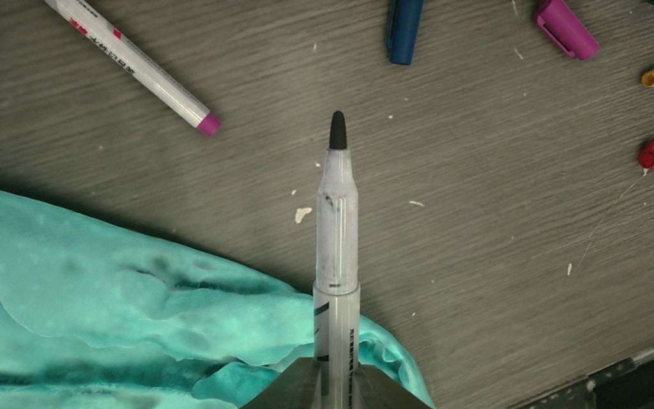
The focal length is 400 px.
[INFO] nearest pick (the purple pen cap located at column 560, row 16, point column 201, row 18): point column 201, row 18
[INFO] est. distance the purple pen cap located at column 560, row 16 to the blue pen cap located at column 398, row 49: 3.4 inches
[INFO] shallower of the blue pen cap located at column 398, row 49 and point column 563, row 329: the blue pen cap located at column 398, row 49
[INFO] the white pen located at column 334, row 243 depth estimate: 3.1 inches
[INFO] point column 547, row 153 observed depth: 9.3 inches
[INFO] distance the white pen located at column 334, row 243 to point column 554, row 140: 8.2 inches
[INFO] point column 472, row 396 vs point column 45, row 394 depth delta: 3.7 inches
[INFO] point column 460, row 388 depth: 10.7 inches
